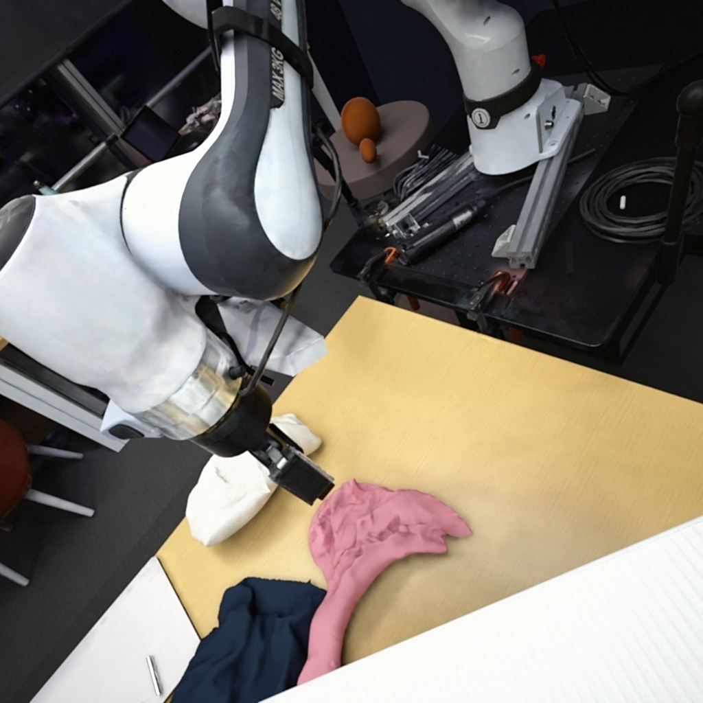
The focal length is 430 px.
Guess how far the spot at (x=639, y=204) is from the lens. Give it in meters.
About 0.714 m.

Guess how far the black cylinder near (x=412, y=248) is from the lens. Give it in meters.
About 0.834 m.

Guess how far the orange rounded ellipsoid near (x=354, y=124) is from the lens. Give it in meters.
About 1.171 m.

Guess how far the pink cloth near (x=347, y=535) is from the lens. Give it in meters.
About 0.577 m.

